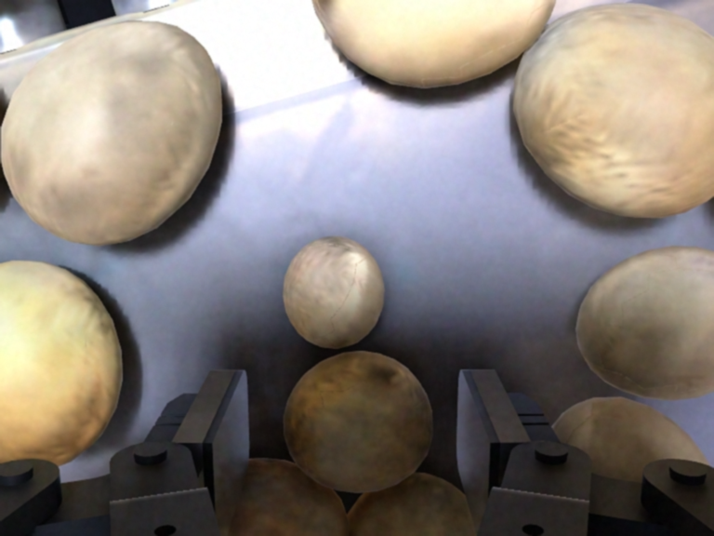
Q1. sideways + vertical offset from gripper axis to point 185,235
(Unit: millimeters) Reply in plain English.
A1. Aiming the tool tip at point 185,235 without moving forward requires 35 mm to the left and 36 mm up.

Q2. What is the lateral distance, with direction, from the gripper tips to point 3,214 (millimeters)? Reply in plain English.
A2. Compared with the fingertips, point 3,214 sits off to the side by 72 mm to the left.

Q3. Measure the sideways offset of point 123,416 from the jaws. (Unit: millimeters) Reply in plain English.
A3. Measured sideways from the fingers, the position of point 123,416 is 50 mm to the left.

